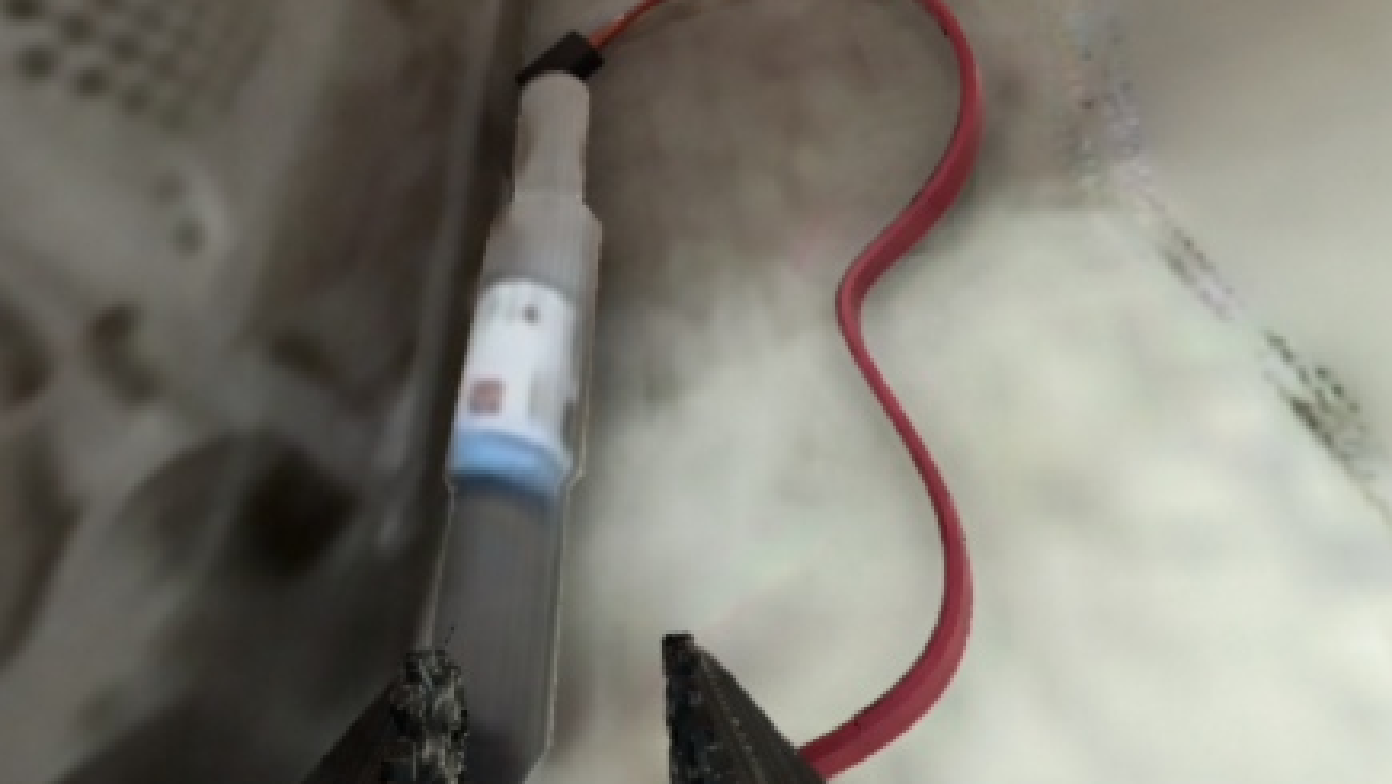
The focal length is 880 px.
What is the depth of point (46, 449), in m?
0.099
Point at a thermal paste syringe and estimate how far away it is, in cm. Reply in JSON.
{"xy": [545, 340], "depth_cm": 16.1}
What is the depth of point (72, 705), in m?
0.094
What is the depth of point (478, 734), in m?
0.124
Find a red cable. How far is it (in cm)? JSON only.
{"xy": [846, 753], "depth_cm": 10.9}
